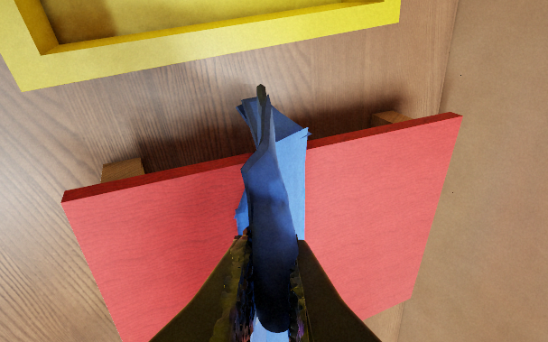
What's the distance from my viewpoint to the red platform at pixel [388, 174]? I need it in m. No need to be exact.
Estimated at 0.39 m.
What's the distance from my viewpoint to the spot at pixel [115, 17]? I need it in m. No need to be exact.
Estimated at 0.29 m.
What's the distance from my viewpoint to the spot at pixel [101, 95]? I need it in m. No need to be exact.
Estimated at 0.31 m.
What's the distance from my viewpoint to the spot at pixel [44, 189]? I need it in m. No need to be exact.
Estimated at 0.33 m.
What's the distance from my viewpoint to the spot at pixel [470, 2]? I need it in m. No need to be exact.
Estimated at 0.43 m.
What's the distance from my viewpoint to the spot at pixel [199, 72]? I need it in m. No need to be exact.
Estimated at 0.34 m.
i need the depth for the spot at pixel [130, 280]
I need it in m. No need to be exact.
It's 0.30 m away.
